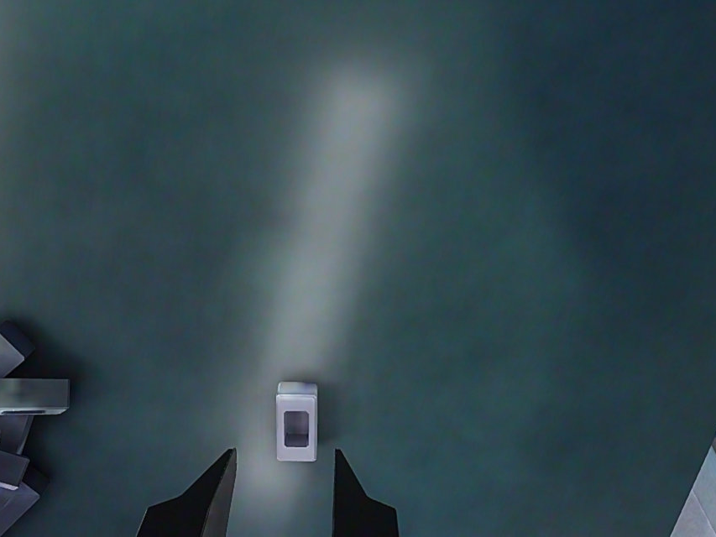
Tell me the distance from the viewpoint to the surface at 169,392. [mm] About 202mm.
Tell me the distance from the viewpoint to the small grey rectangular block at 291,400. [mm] About 194mm.
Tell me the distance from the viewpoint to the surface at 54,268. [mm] About 191mm.
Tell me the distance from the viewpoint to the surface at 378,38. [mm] About 174mm.
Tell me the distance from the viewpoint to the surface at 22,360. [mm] About 189mm.
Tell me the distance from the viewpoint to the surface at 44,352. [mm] About 198mm.
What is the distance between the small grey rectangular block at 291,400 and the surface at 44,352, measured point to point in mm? About 67mm.
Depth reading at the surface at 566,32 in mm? About 175mm.
